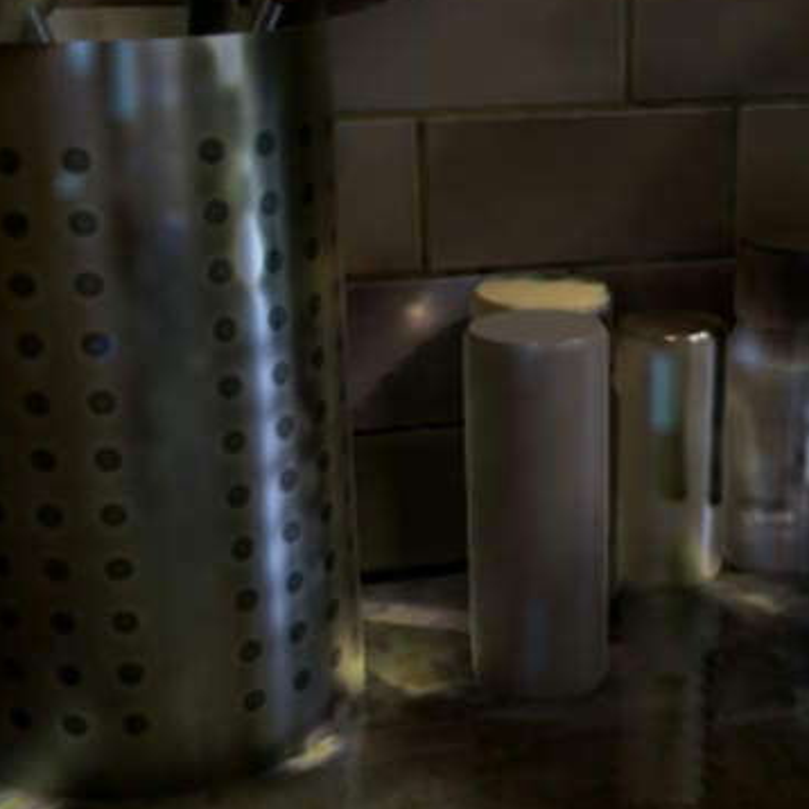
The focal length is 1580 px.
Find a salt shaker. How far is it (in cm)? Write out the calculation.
Location: (563, 414)
Endpoints: (535, 309), (535, 702)
Apparent size = 702 - 309 = 393 px
Real size ≈ 10.6 cm
Depth = focal length * real size / apparent size = 1580 * 10.6 / 393 = 42.6 cm
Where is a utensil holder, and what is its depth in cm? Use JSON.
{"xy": [197, 435], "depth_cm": 36.3}
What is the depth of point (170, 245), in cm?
34.8
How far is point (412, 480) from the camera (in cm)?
50.8
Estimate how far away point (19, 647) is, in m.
0.38
